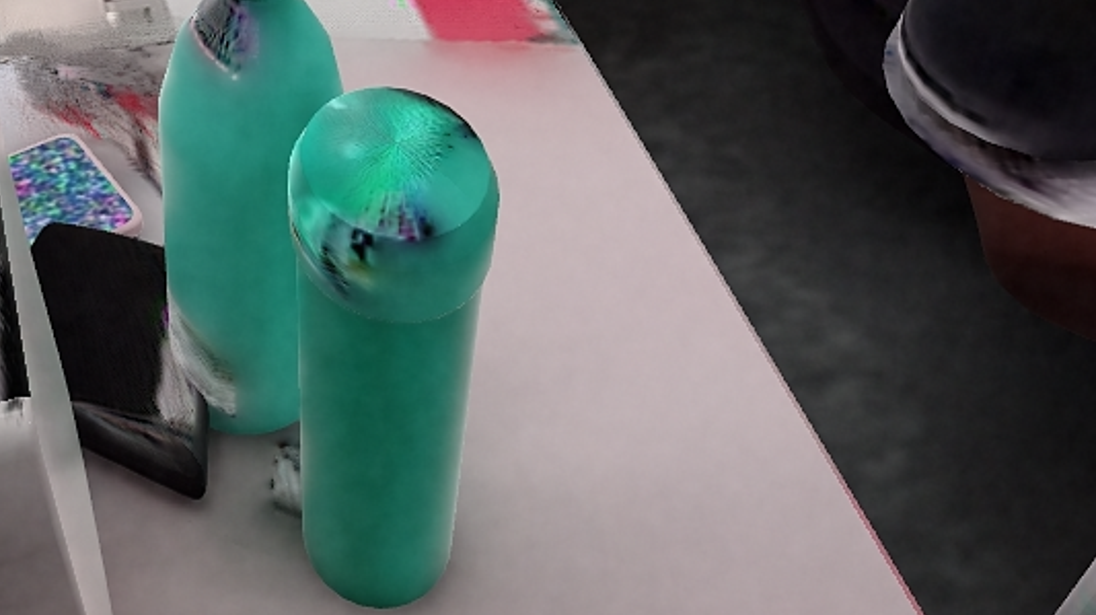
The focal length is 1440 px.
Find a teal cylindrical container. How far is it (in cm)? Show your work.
Location: (385, 544)
Opposite edges: (300, 427), (462, 447)
Apparent size = √((462 − 300)² + (447 − 427)²) = 163 px
True size ≈ 5.8 cm
Depth = focal length × true size ÷ apparent size = 1440 × 5.8 ÷ 163 = 51.2 cm
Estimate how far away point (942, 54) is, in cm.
27.9
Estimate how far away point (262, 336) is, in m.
0.561
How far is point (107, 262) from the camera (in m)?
0.629
